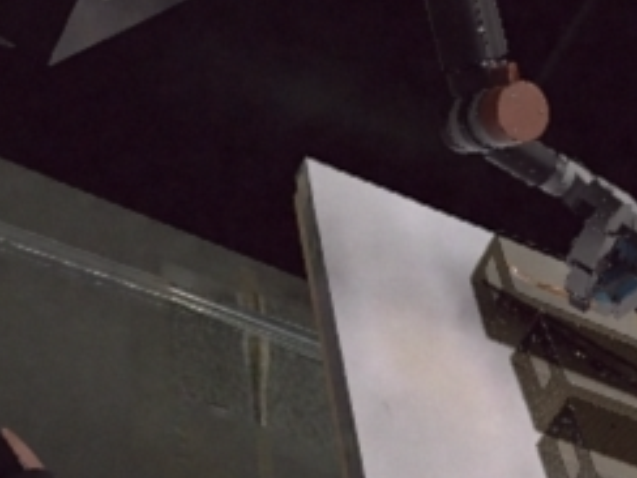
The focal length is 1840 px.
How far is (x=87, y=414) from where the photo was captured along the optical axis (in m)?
2.934

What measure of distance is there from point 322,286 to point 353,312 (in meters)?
0.067

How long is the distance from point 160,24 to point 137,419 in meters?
0.772

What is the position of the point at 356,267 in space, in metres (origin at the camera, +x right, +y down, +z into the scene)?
(0.046, 0.035, 2.238)

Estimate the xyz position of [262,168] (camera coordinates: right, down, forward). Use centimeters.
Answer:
(-10.7, -13.5, 352.1)

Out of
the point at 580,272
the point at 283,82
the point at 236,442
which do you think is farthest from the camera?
the point at 283,82

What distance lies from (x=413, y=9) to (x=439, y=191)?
0.380 meters

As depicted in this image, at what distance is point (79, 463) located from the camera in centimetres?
281.3

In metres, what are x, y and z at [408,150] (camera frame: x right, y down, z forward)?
(0.172, -0.170, 3.537)

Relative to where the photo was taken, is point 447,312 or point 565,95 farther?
point 565,95

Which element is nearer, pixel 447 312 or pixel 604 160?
pixel 447 312

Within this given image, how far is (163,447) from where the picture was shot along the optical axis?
2.958m

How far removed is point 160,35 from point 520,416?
146.3 centimetres

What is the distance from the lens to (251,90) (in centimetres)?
342.7

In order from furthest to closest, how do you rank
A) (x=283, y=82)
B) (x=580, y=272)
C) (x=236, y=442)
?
(x=283, y=82)
(x=236, y=442)
(x=580, y=272)

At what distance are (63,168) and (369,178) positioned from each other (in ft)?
1.921

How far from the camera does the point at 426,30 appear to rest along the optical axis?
3.380 meters

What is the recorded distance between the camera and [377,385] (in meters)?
2.017

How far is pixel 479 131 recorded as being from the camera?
211.3 centimetres

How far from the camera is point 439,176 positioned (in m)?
3.549

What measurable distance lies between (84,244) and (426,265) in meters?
1.192

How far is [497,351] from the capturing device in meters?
2.231

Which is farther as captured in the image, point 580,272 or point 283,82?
point 283,82
